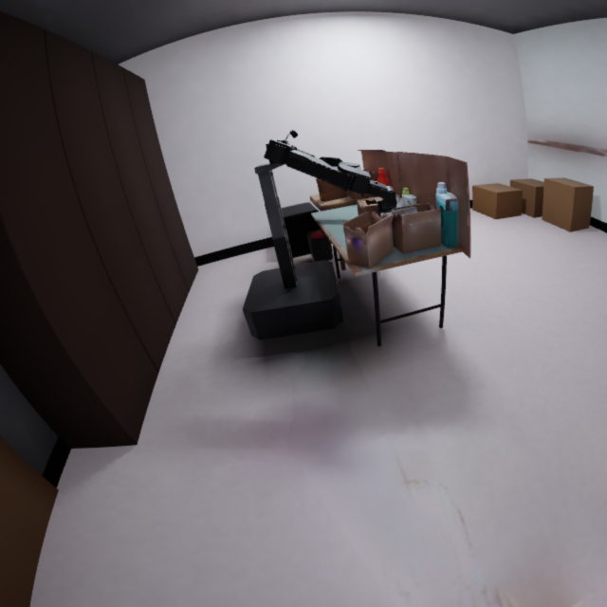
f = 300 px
Could you work out the distance between pixel column 114, row 307 and the teal detergent bottle seen at column 447, row 207? Answer in a sentence.

Taking depth into account, pixel column 114, row 307 and the teal detergent bottle seen at column 447, row 207 are 1.80 meters apart.

Could you work out the distance between pixel column 289, row 283 and pixel column 114, row 252? Answer in a sentence.

Taking depth into account, pixel column 289, row 283 and pixel column 114, row 252 are 1.14 meters apart.

Could you work out the distance between pixel column 82, row 262 and pixel column 50, row 127? Answer in a sentence.

Taking depth into account, pixel column 82, row 262 and pixel column 50, row 127 are 0.74 meters apart.

Could you work out the distance between pixel column 468, row 229 and pixel column 413, row 189? Answer in a sentence.

Taking depth into account, pixel column 468, row 229 and pixel column 413, row 189 are 0.62 meters apart.

